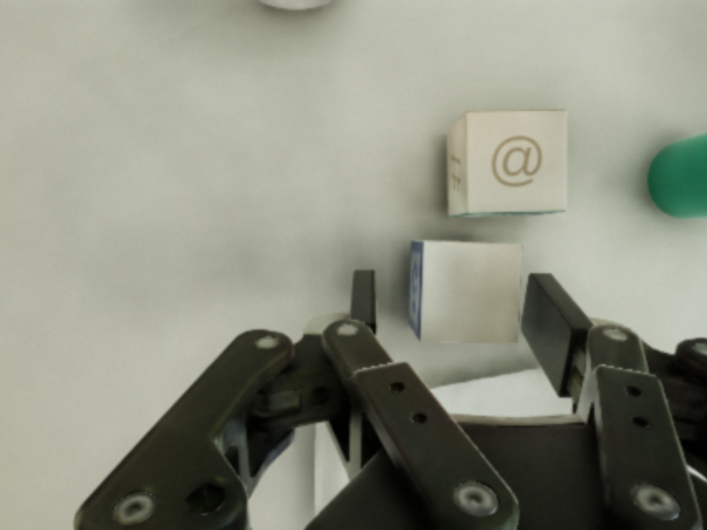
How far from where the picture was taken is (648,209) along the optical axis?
18.2cm

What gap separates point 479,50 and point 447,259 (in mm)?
79

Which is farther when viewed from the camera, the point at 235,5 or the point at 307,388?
the point at 235,5

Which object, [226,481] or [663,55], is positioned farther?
[663,55]

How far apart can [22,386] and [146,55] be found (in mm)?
124

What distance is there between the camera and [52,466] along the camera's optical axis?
0.187 meters

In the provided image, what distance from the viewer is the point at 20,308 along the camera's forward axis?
0.604ft

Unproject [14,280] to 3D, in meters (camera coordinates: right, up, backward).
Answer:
(-0.118, -0.005, -0.184)

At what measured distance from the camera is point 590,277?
184mm

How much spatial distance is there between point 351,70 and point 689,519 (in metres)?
0.157

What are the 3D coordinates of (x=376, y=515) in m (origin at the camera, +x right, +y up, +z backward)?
(0.004, -0.037, -0.077)

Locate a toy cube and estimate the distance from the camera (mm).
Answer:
(439, 290), 153 mm

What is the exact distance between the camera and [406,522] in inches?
2.99

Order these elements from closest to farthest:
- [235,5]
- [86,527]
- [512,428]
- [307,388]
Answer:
[86,527] → [512,428] → [307,388] → [235,5]

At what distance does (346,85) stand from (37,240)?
0.120 m

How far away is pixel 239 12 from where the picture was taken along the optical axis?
0.585 feet

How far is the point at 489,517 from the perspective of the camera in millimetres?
69

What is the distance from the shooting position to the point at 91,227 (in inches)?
7.19
